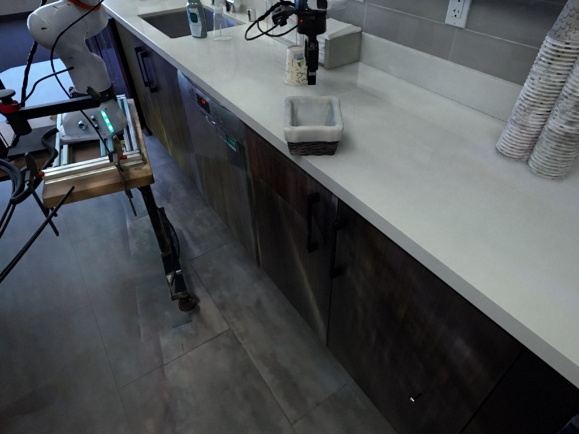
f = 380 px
Q: How far away from the viewer does the dish soap bottle @ <196, 15> sit? Measure in feet.
A: 5.6
Q: For this image, determine the depth of the grey napkin holder @ <334, 52>. Measure in feet.
A: 4.6
Q: The grey napkin holder @ <334, 52> to the dish soap bottle @ <196, 15>, how far? Measure in feet.
A: 2.4
